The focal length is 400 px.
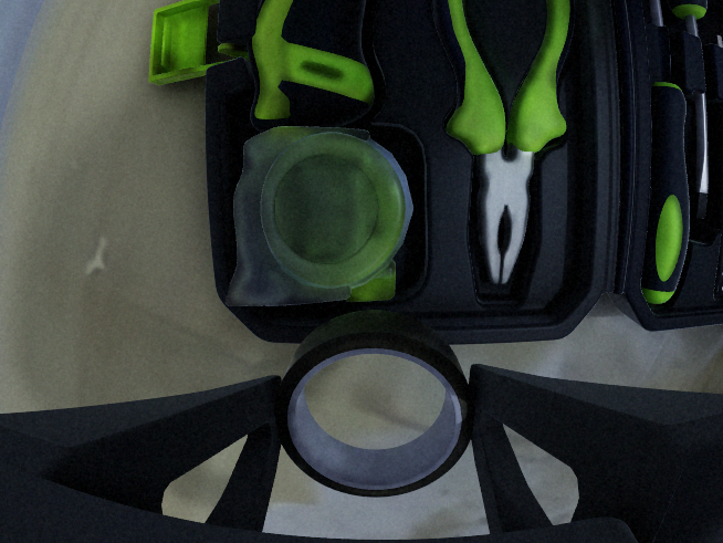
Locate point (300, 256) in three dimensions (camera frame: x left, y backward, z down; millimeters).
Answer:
(21, -137, -5)

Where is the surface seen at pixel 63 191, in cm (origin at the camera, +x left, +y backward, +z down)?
(15.9, -17.2, -4.2)

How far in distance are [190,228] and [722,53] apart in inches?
10.21

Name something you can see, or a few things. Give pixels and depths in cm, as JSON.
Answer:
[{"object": "green tape measure", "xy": [329, 227], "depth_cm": 13.5}, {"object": "tape roll", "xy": [430, 459], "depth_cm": 10.0}, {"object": "green handled pliers", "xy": [474, 127], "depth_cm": 13.4}]

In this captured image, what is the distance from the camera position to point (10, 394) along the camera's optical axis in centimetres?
20.8

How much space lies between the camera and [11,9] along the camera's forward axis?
0.167 meters

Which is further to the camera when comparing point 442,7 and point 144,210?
point 144,210

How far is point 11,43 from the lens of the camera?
18.5cm

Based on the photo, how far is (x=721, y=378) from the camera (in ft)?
0.583

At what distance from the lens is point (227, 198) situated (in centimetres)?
14.2

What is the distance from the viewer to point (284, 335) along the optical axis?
0.480 ft

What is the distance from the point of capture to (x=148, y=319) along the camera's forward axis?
0.185 metres

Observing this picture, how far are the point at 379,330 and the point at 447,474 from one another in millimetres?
150

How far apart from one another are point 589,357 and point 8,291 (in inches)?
13.43

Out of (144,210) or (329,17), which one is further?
(144,210)

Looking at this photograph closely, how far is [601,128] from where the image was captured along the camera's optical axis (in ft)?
0.402

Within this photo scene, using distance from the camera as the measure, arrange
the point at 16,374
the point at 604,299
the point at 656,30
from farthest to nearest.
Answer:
the point at 16,374 > the point at 604,299 > the point at 656,30

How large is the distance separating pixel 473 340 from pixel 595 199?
6.9cm
